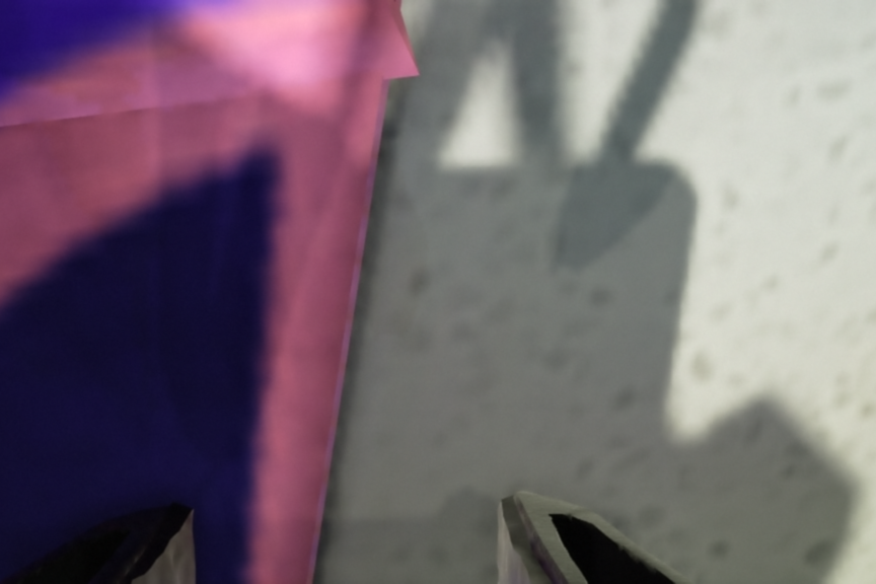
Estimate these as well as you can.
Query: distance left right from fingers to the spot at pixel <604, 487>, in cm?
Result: My estimate is 3.3 centimeters right.
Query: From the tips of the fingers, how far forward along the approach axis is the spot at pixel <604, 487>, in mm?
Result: 36 millimeters from the fingertips.
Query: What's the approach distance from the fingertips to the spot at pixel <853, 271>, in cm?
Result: The spot at pixel <853, 271>: 3.4 centimeters.
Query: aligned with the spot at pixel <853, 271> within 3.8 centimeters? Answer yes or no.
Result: no
